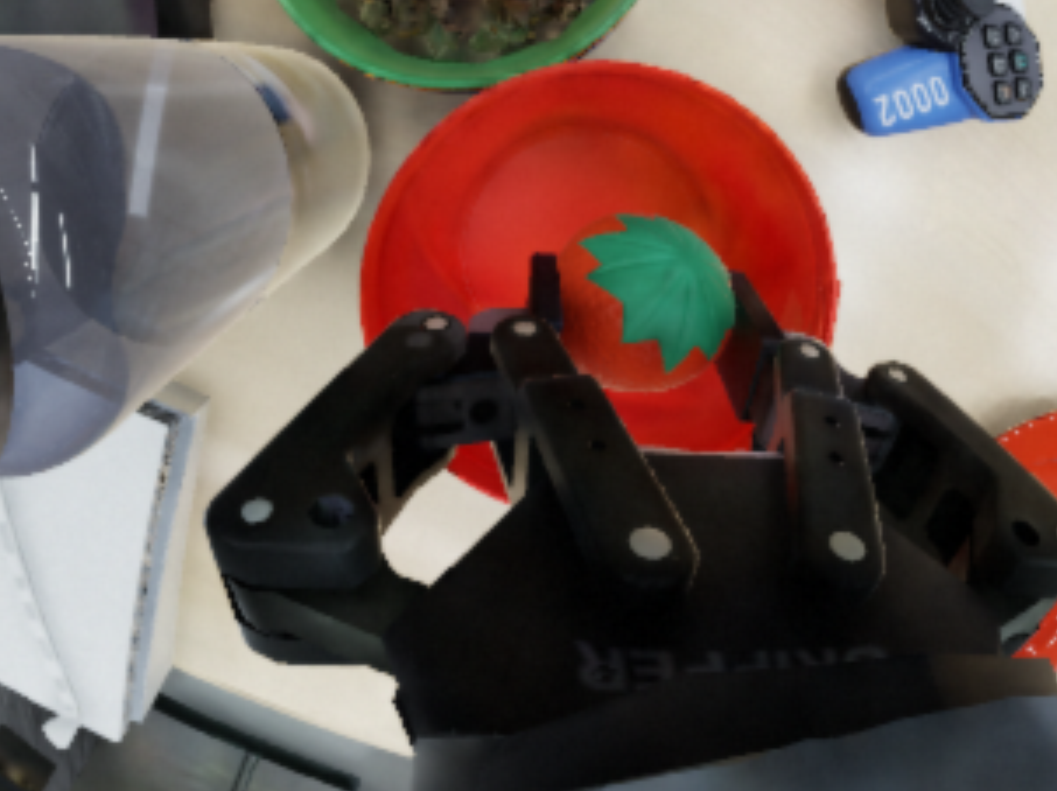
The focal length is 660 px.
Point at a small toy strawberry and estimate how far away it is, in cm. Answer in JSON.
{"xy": [645, 313], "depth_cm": 13.2}
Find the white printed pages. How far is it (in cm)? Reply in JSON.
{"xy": [96, 509], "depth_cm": 26.3}
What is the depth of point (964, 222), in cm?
23.6
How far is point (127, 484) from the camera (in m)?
0.261
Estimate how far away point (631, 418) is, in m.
0.244
